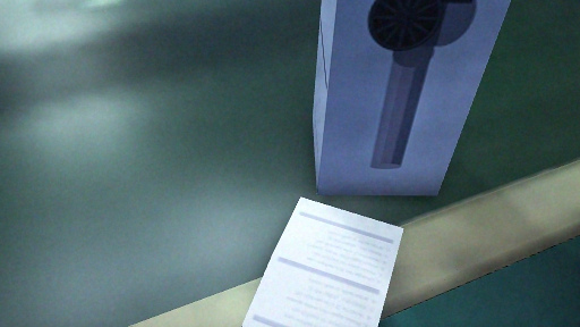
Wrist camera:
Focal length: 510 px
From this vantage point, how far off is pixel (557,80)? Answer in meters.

Roughly 0.360 m

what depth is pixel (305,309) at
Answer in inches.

Roughly 9.2 in

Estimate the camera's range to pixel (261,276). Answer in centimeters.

Roughly 25.1 cm

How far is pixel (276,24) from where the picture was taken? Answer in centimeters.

Roughly 39.8 cm

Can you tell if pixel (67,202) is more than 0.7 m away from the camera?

No

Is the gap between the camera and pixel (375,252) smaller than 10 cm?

No

